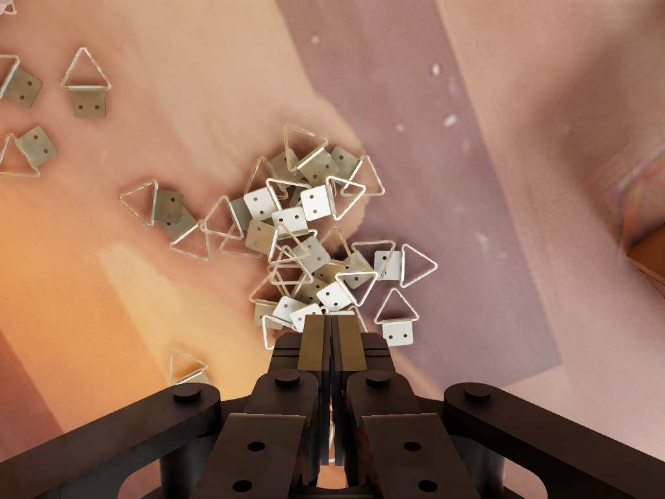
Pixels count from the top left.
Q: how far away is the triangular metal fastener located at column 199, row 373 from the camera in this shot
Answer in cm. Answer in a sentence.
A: Its depth is about 29.5 centimetres.
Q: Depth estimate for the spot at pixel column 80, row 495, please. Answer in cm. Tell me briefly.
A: Depth: 8.7 centimetres.
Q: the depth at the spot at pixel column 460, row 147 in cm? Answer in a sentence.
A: It's about 27.0 centimetres away.
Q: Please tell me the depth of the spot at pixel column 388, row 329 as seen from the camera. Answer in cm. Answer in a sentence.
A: It's roughly 29.0 centimetres from the lens.
